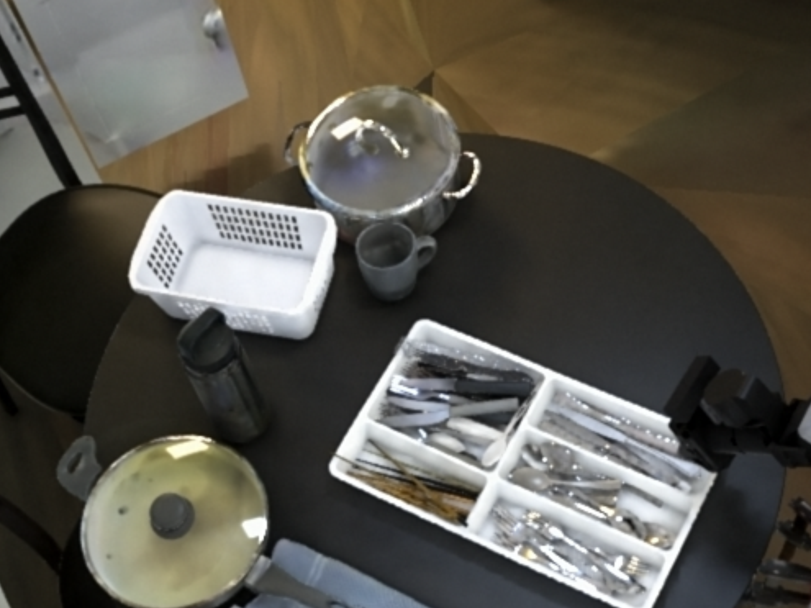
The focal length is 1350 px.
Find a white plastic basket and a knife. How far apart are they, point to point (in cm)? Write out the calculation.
White plastic basket: pixel (284, 285), depth ≈ 216.2 cm
Knife: pixel (569, 423), depth ≈ 198.0 cm
Gap across the image ≈ 48.5 cm
Depth gap = 216.2 − 198.0 = 18.2 cm
Total distance = √(gap across the image² + depth gap²) = √(48.5² + 18.2²) = 51.8 cm
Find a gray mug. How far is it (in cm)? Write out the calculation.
Pixel: (395, 277)
Edge pixels: (369, 288), (407, 227)
Span in the image = √((407 − 369)² + (288 − 227)²) = 72 px
Real span ≈ 11.1 cm
Distance from the camera = focal length × real span / span in the image = 1350 × 11.1 / 72 = 208.1 cm
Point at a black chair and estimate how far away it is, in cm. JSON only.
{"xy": [28, 282], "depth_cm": 258.1}
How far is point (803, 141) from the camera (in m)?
3.061
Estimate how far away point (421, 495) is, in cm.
194.3
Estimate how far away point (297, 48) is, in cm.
337.7
